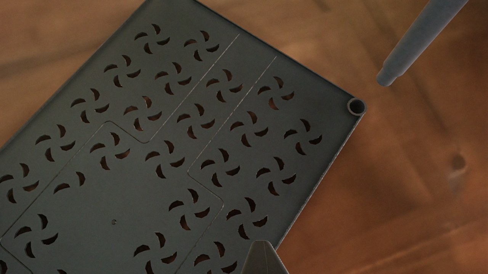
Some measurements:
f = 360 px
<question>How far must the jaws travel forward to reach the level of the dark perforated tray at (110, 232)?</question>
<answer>approximately 13 cm</answer>
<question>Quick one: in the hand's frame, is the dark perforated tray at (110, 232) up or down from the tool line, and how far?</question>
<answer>down by 11 cm</answer>
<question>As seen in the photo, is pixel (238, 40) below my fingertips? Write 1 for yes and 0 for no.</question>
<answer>0</answer>
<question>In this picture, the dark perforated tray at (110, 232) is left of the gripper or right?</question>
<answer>left</answer>
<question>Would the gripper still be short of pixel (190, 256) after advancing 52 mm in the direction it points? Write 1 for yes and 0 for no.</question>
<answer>1</answer>
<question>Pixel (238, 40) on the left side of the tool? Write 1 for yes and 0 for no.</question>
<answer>1</answer>
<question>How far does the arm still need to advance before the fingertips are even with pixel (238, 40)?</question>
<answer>approximately 25 cm</answer>
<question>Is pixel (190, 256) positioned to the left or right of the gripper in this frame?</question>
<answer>left</answer>
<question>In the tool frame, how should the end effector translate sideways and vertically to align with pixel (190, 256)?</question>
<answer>left by 4 cm, down by 12 cm</answer>
